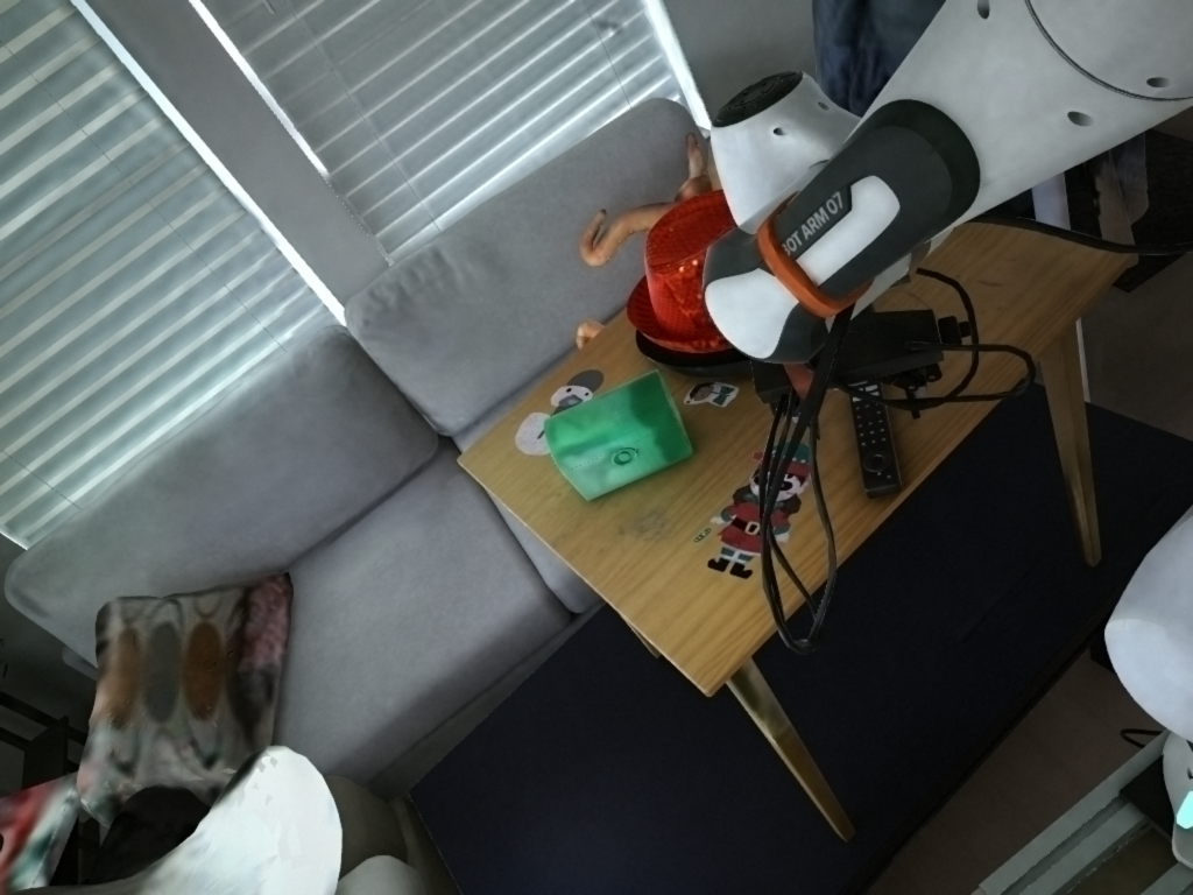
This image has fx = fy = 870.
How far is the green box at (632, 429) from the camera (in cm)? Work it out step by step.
Actual size ≈ 13.8 cm
Opposite edges: (556, 464), (677, 410)
Size in pixels = √((677 - 556)² + (464 - 410)²) = 133 px
Depth = focal length · actual size / size in pixels = 870 · 13.8 / 133 = 90.3 cm
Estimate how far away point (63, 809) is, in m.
1.54
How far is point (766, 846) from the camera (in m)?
1.13
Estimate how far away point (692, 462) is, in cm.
92.5
